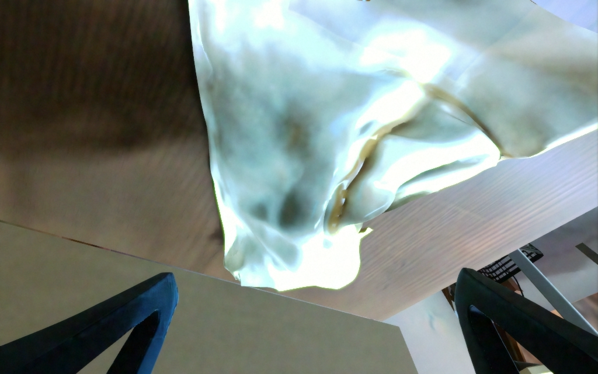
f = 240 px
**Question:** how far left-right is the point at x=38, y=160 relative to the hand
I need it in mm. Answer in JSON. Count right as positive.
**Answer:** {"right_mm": -159}

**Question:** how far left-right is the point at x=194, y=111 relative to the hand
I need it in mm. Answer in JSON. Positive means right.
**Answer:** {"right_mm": -63}

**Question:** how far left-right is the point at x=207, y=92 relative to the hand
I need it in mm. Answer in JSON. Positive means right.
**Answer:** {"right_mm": -51}

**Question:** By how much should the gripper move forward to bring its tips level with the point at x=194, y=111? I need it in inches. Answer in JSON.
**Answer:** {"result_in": 2.5}

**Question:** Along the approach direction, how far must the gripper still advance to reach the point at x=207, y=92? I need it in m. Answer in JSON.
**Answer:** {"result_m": 0.057}

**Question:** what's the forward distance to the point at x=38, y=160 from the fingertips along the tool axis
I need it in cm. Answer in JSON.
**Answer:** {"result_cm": 6.2}

